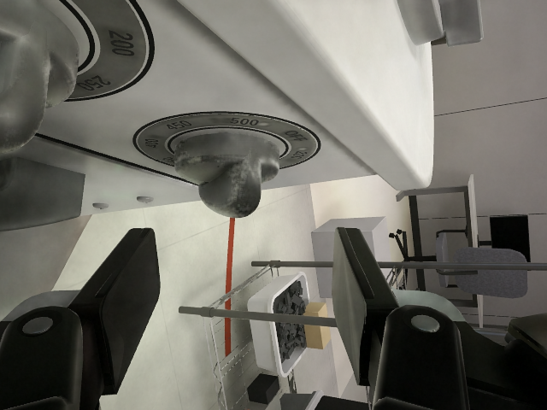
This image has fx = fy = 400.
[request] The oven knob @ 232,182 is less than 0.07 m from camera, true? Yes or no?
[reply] no
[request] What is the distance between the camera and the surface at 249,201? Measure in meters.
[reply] That's 0.115 m.
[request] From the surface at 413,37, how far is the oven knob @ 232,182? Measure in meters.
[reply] About 0.105 m apart.
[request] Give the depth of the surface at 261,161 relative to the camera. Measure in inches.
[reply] I'd estimate 4.7 in.
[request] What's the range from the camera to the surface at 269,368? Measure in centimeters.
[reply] Somewhere near 143.3 cm.
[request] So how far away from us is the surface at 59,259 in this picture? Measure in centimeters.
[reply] Around 28.9 cm.
